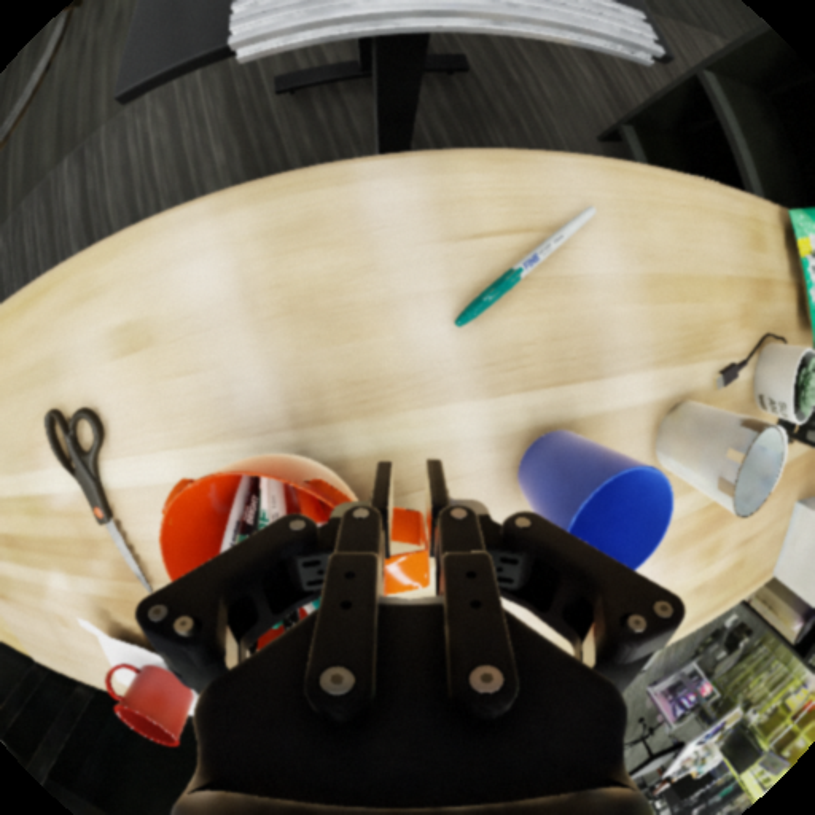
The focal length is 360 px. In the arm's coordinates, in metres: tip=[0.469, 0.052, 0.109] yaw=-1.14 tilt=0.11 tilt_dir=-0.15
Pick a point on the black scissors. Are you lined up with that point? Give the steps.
Black scissors: pixel (89, 484)
Going straight down, the gripper lands at: (399, 420)
Error right in the picture ≈ -0.273 m
Error up in the picture ≈ -0.054 m
Picture right, in the arm's axes = (cos(yaw), sin(yaw)) = (cos(-1.14), sin(-1.14)) = (0.418, -0.909)
Picture up, in the arm's axes = (-sin(yaw), cos(yaw)) = (0.909, 0.418)
Move = error right × picture right + error up × picture up = -0.273 × (0.418, -0.909) + (-0.054) × (0.909, 0.418) = (-0.163, 0.226) m
Goal = tip + move = (0.469, 0.052) + (-0.163, 0.226) = (0.306, 0.278) m
Distance to move = √((-0.163)² + 0.226²) = 0.279 m
Lined up (within 0.02 m)? 0.279 ≥ 0.02, so no
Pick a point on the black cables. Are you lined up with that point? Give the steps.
Black cables: pixel (725, 378)
Going straight down, the gripper lands at: (399, 420)
Error right in the picture ≈ 0.300 m
Error up in the picture ≈ 0.034 m
Picture right, in the arm's axes = (cos(yaw), sin(yaw)) = (cos(-1.14), sin(-1.14)) = (0.418, -0.909)
Picture up, in the arm's axes = (-sin(yaw), cos(yaw)) = (0.909, 0.418)
Move = error right × picture right + error up × picture up = 0.300 × (0.418, -0.909) + 0.034 × (0.909, 0.418) = (0.156, -0.258) m
Goal = tip + move = (0.469, 0.052) + (0.156, -0.258) = (0.625, -0.206) m
Distance to move = √(0.156² + (-0.258)²) = 0.301 m
Lined up (within 0.02 m)? 0.301 ≥ 0.02, so no
